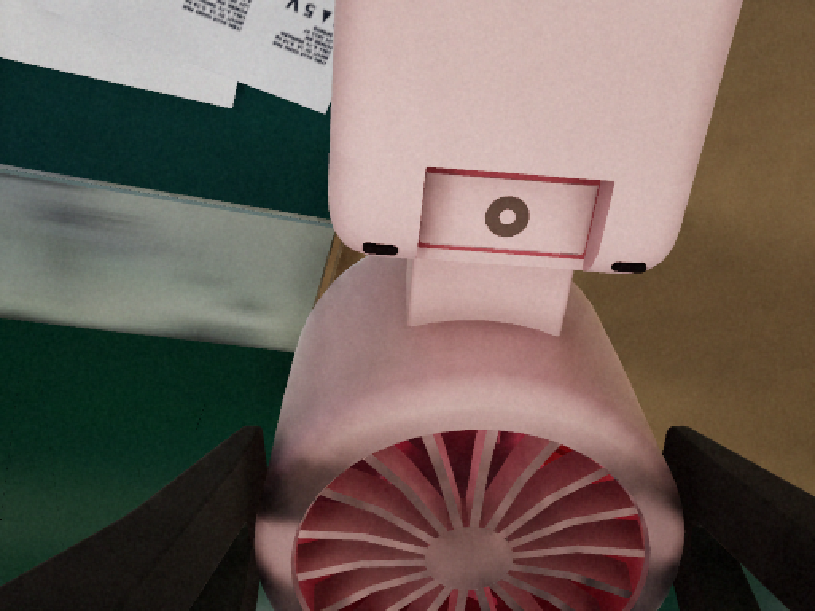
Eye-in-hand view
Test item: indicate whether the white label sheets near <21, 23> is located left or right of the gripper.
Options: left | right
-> left
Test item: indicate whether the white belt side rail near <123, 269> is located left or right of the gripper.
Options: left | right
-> left
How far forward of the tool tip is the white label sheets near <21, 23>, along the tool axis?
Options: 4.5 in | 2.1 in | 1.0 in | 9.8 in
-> 4.5 in
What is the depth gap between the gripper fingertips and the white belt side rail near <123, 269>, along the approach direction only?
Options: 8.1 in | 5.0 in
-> 5.0 in
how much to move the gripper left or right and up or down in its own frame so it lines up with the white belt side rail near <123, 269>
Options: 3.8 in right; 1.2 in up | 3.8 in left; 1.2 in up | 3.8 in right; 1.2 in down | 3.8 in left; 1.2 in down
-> 3.8 in left; 1.2 in down
